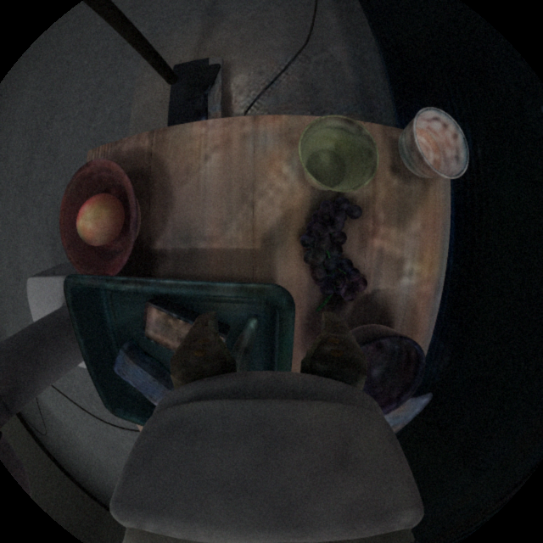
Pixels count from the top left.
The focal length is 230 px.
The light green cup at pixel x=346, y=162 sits 24.2cm from the camera.
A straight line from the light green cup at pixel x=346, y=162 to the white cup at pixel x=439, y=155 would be 16.1cm long.
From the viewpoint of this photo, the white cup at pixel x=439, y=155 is 23.8cm away.
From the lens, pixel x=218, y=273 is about 30.1cm away.
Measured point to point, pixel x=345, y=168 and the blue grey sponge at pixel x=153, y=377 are 41.0cm apart.
